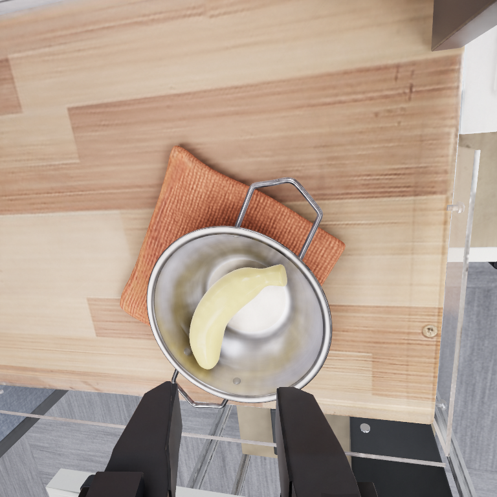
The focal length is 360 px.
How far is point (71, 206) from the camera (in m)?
0.227
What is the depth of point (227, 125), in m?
0.189
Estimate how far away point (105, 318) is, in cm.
25.0
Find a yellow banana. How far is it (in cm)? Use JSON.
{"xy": [225, 293], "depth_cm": 18.9}
